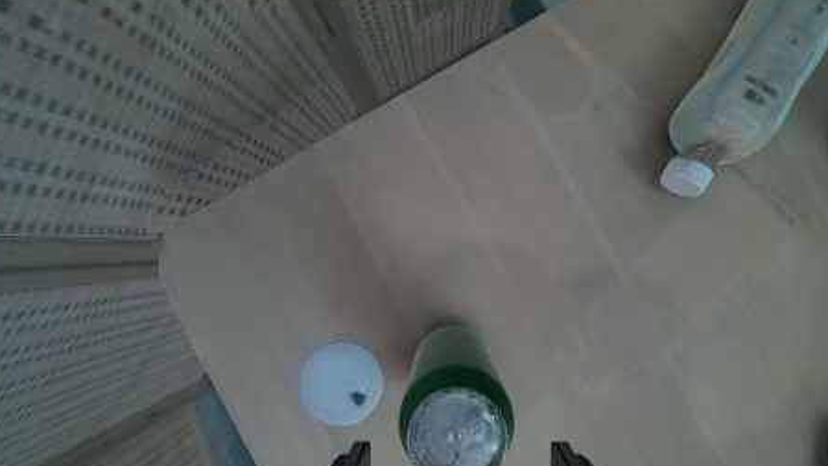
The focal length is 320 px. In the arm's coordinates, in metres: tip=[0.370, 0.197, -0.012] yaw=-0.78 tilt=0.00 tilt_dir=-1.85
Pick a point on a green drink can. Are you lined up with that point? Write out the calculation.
Green drink can: pixel (471, 419)
Spot straight below the gripper: (459, 439)
Gap right in the picture ~ 0.006 m
Gap up in the picture ~ 0.011 m
Picture right, in the arm's axes = (cos(yaw), sin(yaw)) = (cos(-0.78), sin(-0.78)) = (0.711, -0.703)
Picture up, in the arm's axes = (-sin(yaw), cos(yaw)) = (0.703, 0.711)
Move = gap right * picture right + gap up * picture up = 0.006 * (0.711, -0.703) + 0.011 * (0.703, 0.711) = (0.012, 0.004) m
Target = tip + move = (0.370, 0.197) + (0.012, 0.004) = (0.382, 0.201) m
Length of the move = sqrt(0.012**2 + 0.004**2) = 0.013 m
Lined up (within 0.02 m)? 0.013 < 0.02, so yes
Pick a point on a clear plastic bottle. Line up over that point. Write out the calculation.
Clear plastic bottle: pixel (777, 15)
Spot straight below the gripper: (459, 439)
Gap right in the picture ~ 0.227 m
Gap up in the picture ~ 0.265 m
Picture right, in the arm's axes = (cos(yaw), sin(yaw)) = (cos(-0.78), sin(-0.78)) = (0.711, -0.703)
Picture up, in the arm's axes = (-sin(yaw), cos(yaw)) = (0.703, 0.711)
Move = gap right * picture right + gap up * picture up = 0.227 * (0.711, -0.703) + 0.265 * (0.703, 0.711) = (0.348, 0.029) m
Target = tip + move = (0.370, 0.197) + (0.348, 0.029) = (0.718, 0.226) m
Length of the move = sqrt(0.348**2 + 0.029**2) = 0.349 m
Lined up already (within 0.02 m)? 0.349 >= 0.02, so no
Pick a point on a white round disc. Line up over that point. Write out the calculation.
White round disc: pixel (353, 389)
Spot straight below the gripper: (459, 439)
Gap right in the picture ~ -0.086 m
Gap up in the picture ~ -0.022 m, after correcting for the viewing angle (in raw pixels, the point is above the landing spot)
Picture right, in the arm's axes = (cos(yaw), sin(yaw)) = (cos(-0.78), sin(-0.78)) = (0.711, -0.703)
Picture up, in the arm's axes = (-sin(yaw), cos(yaw)) = (0.703, 0.711)
Move = gap right * picture right + gap up * picture up = -0.086 * (0.711, -0.703) + (-0.022) * (0.703, 0.711) = (-0.077, 0.045) m
Target = tip + move = (0.370, 0.197) + (-0.077, 0.045) = (0.293, 0.242) m
Length of the move = sqrt((-0.077)**2 + 0.045**2) = 0.089 m
Lined up already (within 0.02 m)? 0.089 >= 0.02, so no
